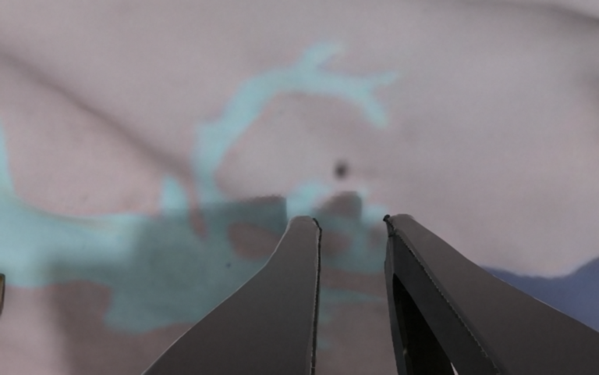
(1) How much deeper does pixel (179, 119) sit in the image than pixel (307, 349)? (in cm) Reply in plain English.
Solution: That's about 7.8 cm.
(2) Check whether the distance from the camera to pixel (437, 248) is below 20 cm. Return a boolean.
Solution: True
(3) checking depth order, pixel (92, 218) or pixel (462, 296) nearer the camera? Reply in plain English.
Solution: Looks like pixel (462, 296).
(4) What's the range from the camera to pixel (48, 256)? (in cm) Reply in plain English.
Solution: Its depth is about 17.5 cm.
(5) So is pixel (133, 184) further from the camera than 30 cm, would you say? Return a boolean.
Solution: False
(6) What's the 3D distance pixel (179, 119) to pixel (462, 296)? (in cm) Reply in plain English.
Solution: They're about 8.6 cm apart.
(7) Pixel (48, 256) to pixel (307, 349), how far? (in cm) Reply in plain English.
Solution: ~12.9 cm
